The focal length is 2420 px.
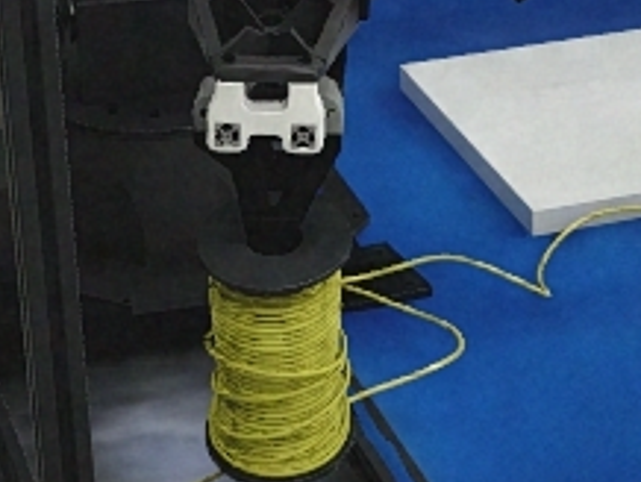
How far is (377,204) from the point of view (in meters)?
1.385

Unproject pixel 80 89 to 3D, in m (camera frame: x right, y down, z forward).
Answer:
(-0.122, -0.077, 1.235)

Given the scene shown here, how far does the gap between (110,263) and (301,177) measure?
10.53 inches

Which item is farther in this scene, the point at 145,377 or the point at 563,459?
the point at 145,377

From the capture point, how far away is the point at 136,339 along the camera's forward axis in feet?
4.116

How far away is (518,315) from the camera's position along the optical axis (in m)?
1.263

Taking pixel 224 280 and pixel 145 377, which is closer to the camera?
pixel 224 280

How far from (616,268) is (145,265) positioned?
0.258 meters

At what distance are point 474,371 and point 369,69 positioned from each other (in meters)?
0.394

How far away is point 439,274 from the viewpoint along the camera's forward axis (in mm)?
1306

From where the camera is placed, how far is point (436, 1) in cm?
166.4

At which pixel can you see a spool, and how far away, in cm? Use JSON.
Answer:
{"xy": [269, 342], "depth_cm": 101.0}

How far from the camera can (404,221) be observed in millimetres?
1364

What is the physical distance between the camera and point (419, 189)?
1.401 meters

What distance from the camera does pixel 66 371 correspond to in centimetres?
94.8

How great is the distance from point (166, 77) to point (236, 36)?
0.294m

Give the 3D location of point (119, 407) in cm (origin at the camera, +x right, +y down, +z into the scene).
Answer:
(-9.9, 8.2, 119.4)
